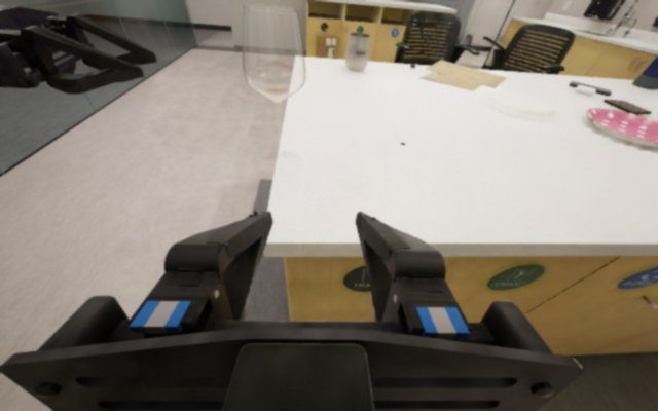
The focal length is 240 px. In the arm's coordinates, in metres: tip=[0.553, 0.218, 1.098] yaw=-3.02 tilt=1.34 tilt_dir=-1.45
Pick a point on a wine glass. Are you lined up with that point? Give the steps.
Wine glass: pixel (270, 28)
Spot straight below the gripper: (305, 403)
Gap right in the image ≈ -0.061 m
Gap up in the image ≈ 0.216 m
Image right, in the arm's axes = (cos(yaw), sin(yaw)) = (cos(-3.02), sin(-3.02)) = (-0.993, -0.121)
Image up, in the arm's axes = (-sin(yaw), cos(yaw)) = (0.121, -0.993)
Move = gap right * image right + gap up * image up = -0.061 * (-0.993, -0.121) + 0.216 * (0.121, -0.993) = (0.087, -0.207) m
Target = tip + move = (0.553, 0.218) + (0.087, -0.207) = (0.640, 0.011) m
Length of the move = sqrt(0.087^2 + (-0.207)^2) = 0.225 m
Lined up (within 0.02 m)? 0.225 >= 0.02, so no
